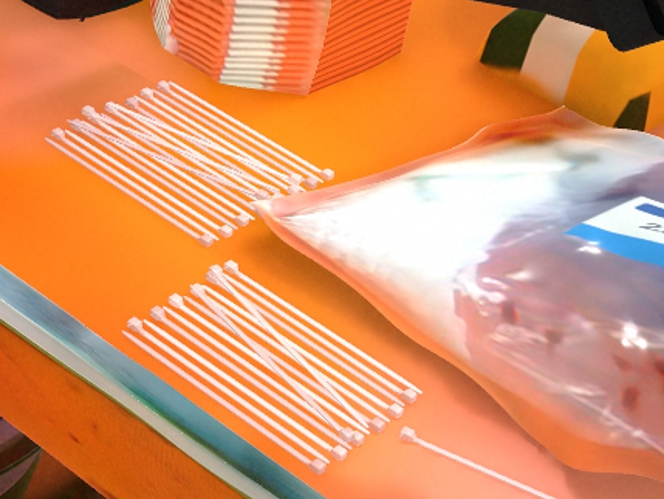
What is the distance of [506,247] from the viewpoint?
0.598m

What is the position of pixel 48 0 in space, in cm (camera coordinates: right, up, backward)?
(-13.5, 11.8, -76.4)

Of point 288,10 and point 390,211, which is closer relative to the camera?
point 390,211

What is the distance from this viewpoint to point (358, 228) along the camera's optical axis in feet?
2.035

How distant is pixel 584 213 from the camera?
60.8 cm

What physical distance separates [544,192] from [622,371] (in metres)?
0.099

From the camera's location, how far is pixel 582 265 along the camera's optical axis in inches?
22.98

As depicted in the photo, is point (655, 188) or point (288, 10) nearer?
point (655, 188)

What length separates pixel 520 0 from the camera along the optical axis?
491 millimetres

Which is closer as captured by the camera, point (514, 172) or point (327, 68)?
point (514, 172)

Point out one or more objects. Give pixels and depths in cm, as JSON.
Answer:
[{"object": "white zip tie", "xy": [341, 451], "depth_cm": 55.4}]

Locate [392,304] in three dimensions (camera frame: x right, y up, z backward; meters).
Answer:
(0.023, -0.021, -0.604)

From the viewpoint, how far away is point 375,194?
64.2 centimetres

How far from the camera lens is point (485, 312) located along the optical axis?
1.901 ft

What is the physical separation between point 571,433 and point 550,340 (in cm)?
3.4

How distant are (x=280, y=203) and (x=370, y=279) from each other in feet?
0.182

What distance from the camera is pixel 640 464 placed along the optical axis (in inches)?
21.09

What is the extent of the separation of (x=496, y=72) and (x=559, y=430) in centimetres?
25.3
